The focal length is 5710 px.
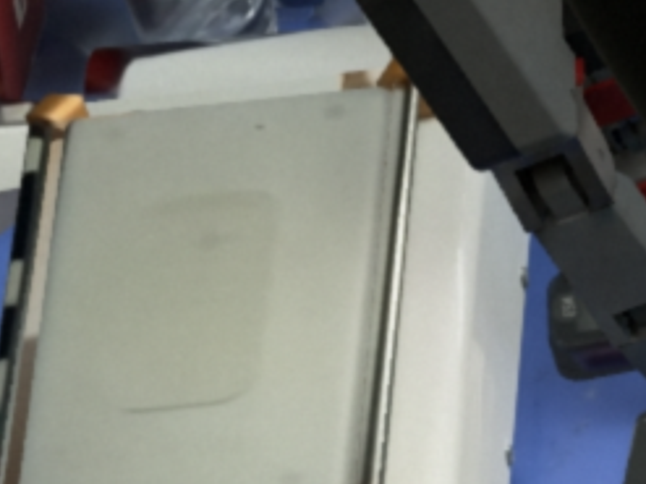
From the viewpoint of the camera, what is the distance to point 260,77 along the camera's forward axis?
94.54 inches

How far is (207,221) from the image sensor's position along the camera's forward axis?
7.352 ft

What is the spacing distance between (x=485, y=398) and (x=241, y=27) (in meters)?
0.294

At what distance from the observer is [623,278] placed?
2207 millimetres

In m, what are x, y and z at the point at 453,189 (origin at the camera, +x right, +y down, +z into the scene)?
(0.051, -0.021, 2.246)

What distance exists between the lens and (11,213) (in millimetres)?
2442

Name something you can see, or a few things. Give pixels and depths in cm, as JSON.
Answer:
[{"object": "white rectangular box", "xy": [320, 472], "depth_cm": 213.0}]

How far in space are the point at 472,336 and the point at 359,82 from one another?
14.0cm

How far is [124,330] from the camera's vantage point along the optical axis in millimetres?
2209

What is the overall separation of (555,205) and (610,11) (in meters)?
0.684

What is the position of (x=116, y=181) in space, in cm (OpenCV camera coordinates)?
(-8.2, -2.4, 226.9)

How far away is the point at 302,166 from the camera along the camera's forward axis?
225.0cm

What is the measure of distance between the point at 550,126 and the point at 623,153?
174 mm

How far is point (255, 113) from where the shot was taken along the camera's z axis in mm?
2278

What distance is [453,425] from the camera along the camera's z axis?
7.109 ft
